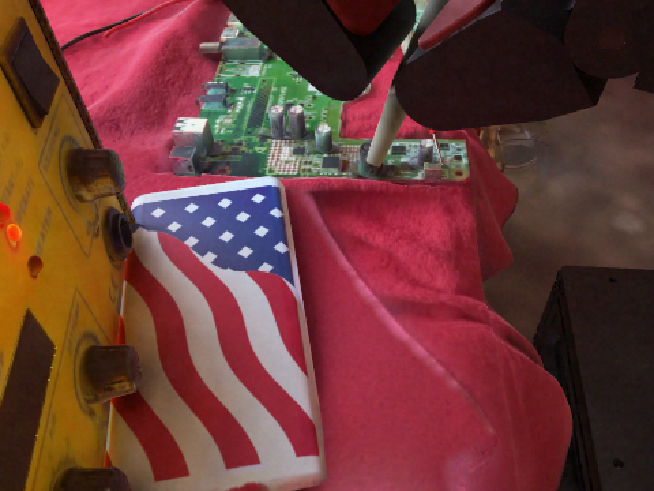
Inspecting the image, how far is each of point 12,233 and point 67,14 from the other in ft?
1.239

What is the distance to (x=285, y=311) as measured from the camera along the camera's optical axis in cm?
21.5

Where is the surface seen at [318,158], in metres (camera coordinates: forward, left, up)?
(0.304, 0.005, 0.046)

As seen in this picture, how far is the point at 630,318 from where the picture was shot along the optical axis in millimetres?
677

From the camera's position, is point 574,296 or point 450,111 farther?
point 574,296

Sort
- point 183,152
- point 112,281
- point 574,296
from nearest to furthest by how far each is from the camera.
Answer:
point 112,281
point 183,152
point 574,296

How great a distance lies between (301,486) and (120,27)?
37.1cm

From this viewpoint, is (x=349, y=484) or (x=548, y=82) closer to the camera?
(x=548, y=82)

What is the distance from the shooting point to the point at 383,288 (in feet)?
0.791

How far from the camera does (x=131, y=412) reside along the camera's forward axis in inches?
7.51

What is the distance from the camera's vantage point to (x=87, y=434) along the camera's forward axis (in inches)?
7.08

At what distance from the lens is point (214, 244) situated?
0.240m

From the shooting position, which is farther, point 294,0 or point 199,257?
point 199,257

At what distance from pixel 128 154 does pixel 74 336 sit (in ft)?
0.489

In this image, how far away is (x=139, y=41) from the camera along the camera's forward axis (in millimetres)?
404

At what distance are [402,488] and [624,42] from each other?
136mm

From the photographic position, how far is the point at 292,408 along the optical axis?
0.619 ft

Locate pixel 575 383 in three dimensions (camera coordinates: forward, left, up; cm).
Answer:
(64.9, -28.3, -15.8)

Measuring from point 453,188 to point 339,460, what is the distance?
0.153 metres

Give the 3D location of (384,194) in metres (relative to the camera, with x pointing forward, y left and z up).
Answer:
(0.276, -0.028, 0.025)

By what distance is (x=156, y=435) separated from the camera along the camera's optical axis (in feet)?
0.607

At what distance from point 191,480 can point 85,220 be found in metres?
0.096

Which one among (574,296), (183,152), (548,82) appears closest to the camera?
(548,82)
